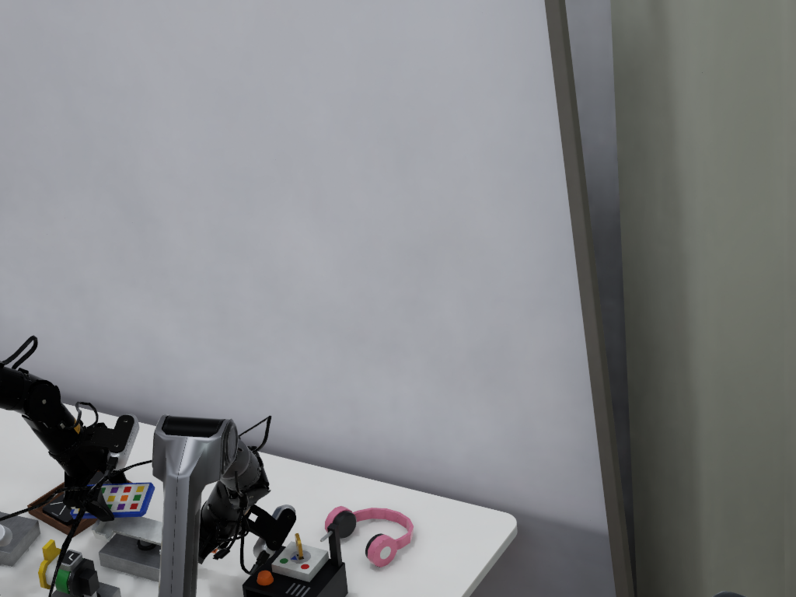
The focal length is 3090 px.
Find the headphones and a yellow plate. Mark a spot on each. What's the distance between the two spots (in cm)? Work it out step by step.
Headphones: pixel (375, 553), depth ≈ 439.1 cm
Yellow plate: pixel (52, 549), depth ≈ 434.4 cm
Gap in the image plane ≈ 45.5 cm
Depth gap = 439.1 − 434.4 = 4.7 cm
Total distance = √(gap in the image plane² + depth gap²) = √(45.5² + 4.7²) = 45.7 cm
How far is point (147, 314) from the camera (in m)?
4.693
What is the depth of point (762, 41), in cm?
405.5
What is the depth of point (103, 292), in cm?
471.3
